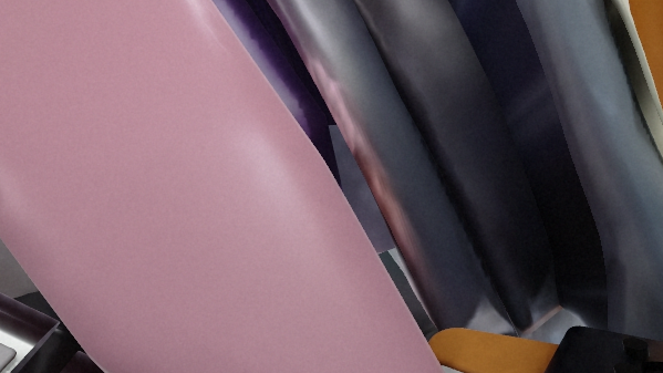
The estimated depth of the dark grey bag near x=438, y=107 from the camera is 6.2 inches.
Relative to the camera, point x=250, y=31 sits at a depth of 6.6 inches.
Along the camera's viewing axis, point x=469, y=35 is 6.2 inches out.
